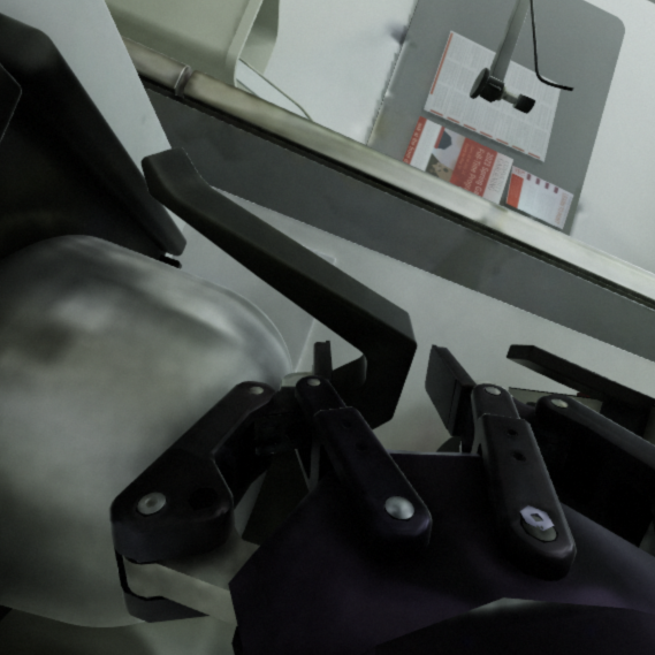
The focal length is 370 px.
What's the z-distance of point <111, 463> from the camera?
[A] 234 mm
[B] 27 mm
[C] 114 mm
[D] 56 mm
C
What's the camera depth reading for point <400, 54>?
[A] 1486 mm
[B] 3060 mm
A
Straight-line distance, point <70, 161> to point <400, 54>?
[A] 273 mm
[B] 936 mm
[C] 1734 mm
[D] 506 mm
C
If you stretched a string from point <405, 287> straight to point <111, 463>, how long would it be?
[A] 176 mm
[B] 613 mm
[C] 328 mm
C
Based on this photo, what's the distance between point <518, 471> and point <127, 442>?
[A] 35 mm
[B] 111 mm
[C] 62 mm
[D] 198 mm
B
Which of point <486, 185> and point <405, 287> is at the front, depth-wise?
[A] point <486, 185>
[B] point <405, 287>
B
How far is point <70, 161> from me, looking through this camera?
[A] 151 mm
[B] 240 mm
A
